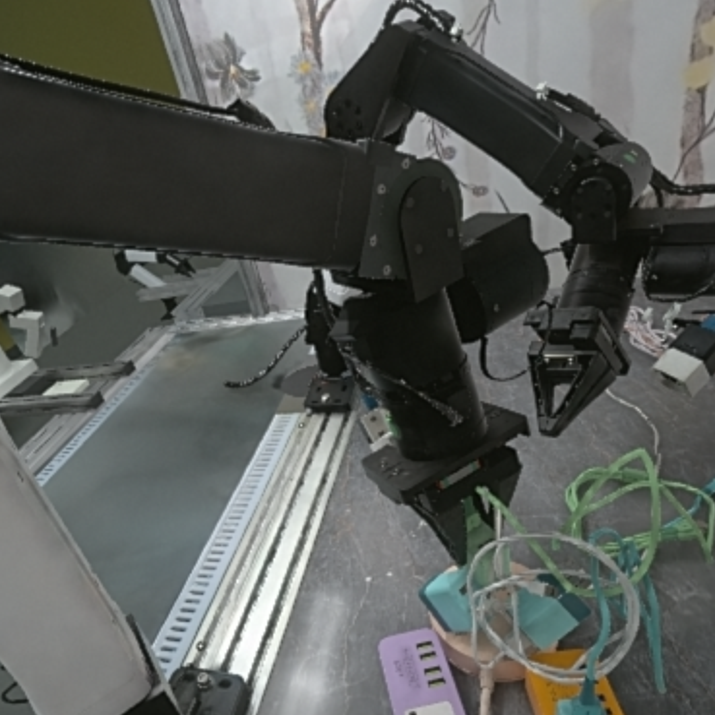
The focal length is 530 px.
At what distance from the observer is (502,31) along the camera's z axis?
2.992ft

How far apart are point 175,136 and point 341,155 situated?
0.246 ft

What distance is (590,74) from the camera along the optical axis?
36.21 inches

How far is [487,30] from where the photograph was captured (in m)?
0.91

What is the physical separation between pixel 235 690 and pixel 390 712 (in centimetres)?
12.7

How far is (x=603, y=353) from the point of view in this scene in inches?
19.64

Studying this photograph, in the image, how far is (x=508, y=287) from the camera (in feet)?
1.16

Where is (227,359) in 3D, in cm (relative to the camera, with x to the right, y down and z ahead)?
(-26.3, 2.0, 100.5)

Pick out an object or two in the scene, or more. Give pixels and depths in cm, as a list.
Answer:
- coiled white cable (634,617): 29.9 cm
- green charging cable (653,483): 30.6 cm

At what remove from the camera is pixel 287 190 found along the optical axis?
24.6 cm

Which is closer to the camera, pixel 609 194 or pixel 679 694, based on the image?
pixel 679 694

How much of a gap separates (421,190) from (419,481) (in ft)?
0.55

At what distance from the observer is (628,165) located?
1.667 feet

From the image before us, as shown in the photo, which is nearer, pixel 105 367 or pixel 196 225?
pixel 196 225

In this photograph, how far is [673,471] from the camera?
0.57m

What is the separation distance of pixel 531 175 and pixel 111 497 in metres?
0.63

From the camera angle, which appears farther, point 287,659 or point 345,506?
point 345,506

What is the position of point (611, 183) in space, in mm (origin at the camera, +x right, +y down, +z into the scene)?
(203, -134, 504)
